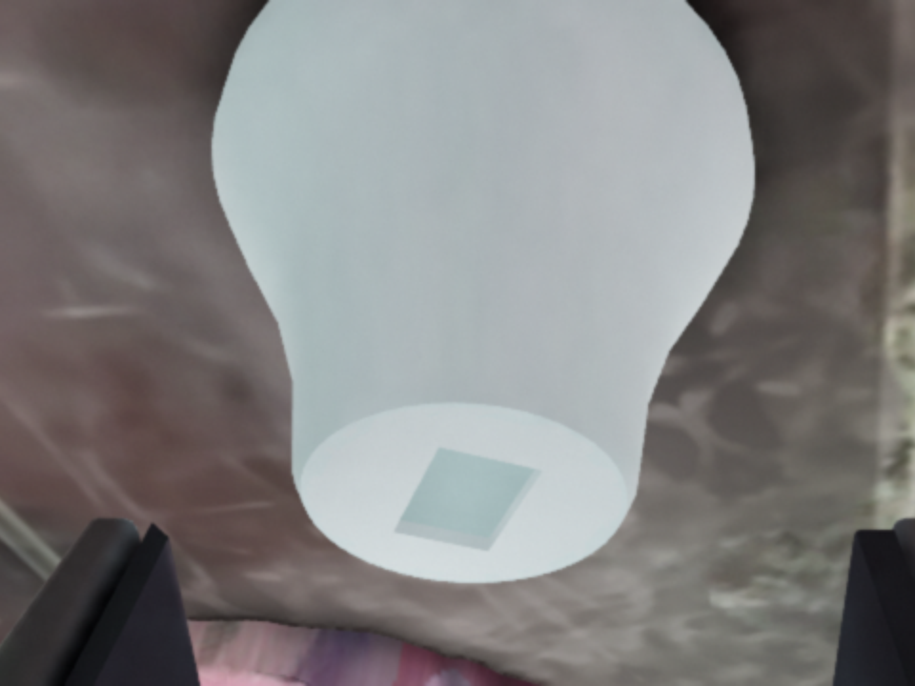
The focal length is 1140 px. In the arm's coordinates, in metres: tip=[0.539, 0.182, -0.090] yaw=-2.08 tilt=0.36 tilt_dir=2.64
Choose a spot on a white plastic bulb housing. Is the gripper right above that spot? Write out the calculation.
White plastic bulb housing: at (551, 277)
Where the gripper would land: (520, 531)
Offset right in the image ≈ 0.003 m
Offset up in the image ≈ 0.020 m
Image right, in the arm's axes = (cos(yaw), sin(yaw)) = (cos(-2.08), sin(-2.08)) = (-0.487, -0.873)
Image up, in the arm's axes = (-sin(yaw), cos(yaw)) = (0.873, -0.487)
Move = offset right × image right + offset up × image up = 0.003 × (-0.487, -0.873) + 0.020 × (0.873, -0.487) = (0.016, -0.012) m
Goal = tip + move = (0.539, 0.182) + (0.016, -0.012) = (0.555, 0.170) m
Length of the move = √(0.016² + (-0.012)²) = 0.02000 m
Lined up (within 0.02 m)? 0.02000 ≥ 0.02, so no
